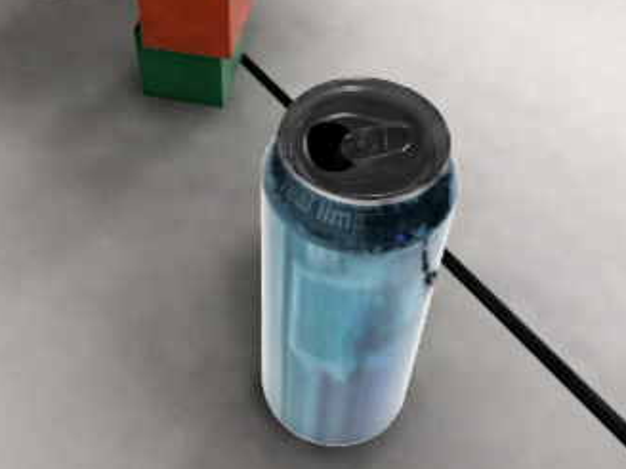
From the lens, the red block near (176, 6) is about 18 inches away.
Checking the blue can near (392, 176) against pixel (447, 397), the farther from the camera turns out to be pixel (447, 397).
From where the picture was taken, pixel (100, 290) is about 17 inches away.
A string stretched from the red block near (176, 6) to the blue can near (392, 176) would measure 9 inches.
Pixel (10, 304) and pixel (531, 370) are 10 inches apart.
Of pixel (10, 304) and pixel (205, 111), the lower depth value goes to pixel (10, 304).
